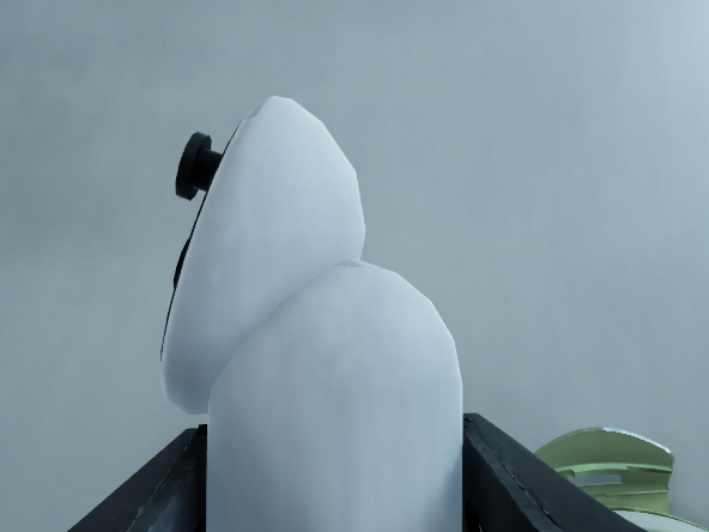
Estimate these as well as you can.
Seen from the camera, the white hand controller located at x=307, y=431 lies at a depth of seven centimetres.
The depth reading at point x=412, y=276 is twenty-two centimetres.
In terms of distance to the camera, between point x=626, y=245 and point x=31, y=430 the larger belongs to point x=626, y=245.
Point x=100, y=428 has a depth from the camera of nineteen centimetres.
